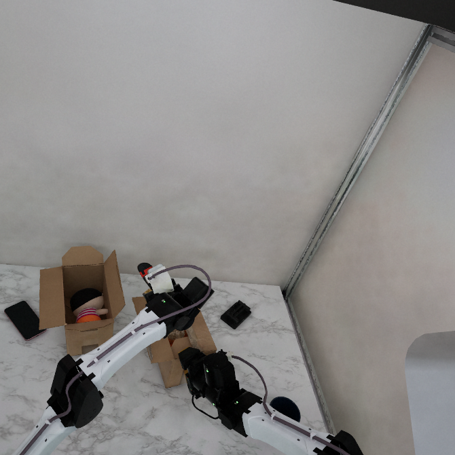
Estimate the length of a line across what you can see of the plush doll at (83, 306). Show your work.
Real size ≈ 10.4 cm
Edges: (71, 310), (103, 300)
Size in the image = sqrt((103 - 71)^2 + (310 - 300)^2) = 34 px
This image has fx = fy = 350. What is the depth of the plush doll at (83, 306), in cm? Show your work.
Distance from the camera = focal length * real size / size in the image = 350 * 10.4 / 34 = 107.1 cm
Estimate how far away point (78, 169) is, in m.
1.06
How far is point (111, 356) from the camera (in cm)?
67.9
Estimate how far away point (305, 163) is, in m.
1.10
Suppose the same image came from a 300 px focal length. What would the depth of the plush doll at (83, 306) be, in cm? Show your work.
Distance from the camera = focal length * real size / size in the image = 300 * 10.4 / 34 = 91.8 cm
